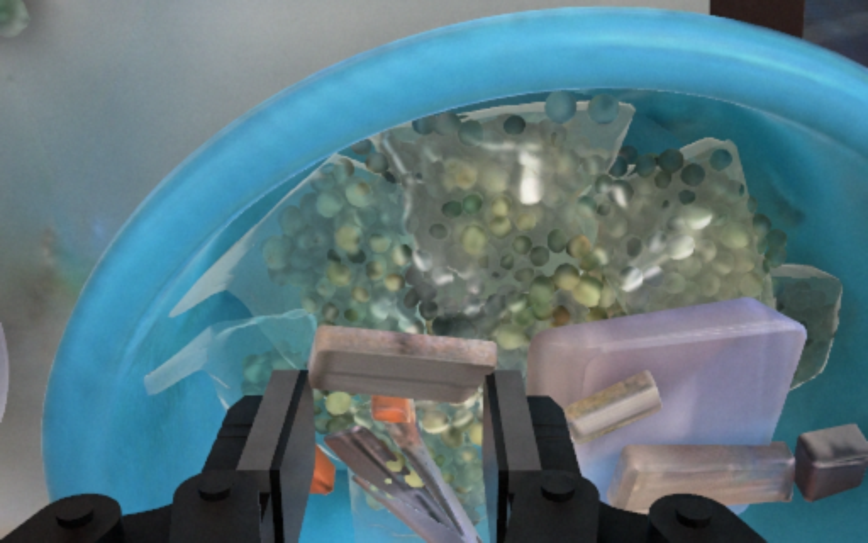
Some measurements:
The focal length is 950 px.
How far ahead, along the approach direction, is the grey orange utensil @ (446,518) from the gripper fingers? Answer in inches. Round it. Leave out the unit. 4
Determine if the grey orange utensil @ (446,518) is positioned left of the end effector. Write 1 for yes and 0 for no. 0
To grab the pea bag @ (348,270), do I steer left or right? left
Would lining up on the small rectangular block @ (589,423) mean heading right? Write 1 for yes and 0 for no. 1
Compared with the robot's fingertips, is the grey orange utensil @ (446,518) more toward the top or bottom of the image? bottom
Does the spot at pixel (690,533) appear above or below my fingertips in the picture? below
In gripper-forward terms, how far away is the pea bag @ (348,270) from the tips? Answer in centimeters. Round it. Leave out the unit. 8
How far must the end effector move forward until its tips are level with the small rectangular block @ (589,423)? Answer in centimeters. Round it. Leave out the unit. 7
